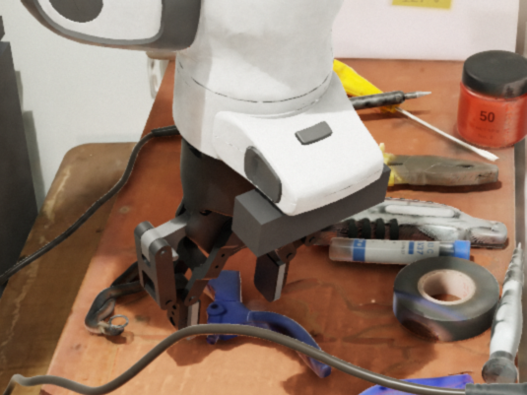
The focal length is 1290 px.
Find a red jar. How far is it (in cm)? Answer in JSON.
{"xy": [484, 114], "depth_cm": 102.6}
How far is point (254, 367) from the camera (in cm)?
84.7
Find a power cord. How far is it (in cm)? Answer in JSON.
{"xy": [378, 379], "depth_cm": 60.0}
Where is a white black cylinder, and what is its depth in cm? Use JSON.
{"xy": [505, 358], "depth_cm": 81.1}
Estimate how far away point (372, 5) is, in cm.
114.1
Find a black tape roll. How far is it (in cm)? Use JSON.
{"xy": [477, 315], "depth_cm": 84.8}
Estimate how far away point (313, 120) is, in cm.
70.3
